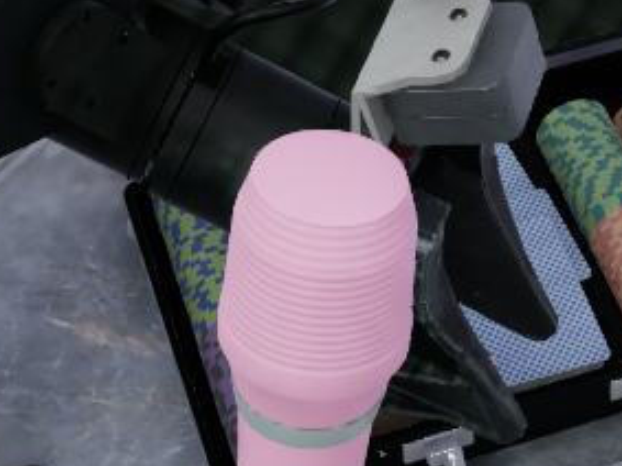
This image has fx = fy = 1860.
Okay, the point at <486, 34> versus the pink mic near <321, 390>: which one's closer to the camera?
The pink mic near <321, 390>
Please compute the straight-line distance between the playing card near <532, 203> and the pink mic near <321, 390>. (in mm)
498 millimetres
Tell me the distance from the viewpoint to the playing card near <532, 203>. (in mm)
917 millimetres
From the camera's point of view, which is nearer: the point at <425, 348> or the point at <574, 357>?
The point at <425, 348>
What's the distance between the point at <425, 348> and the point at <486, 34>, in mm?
130 millimetres
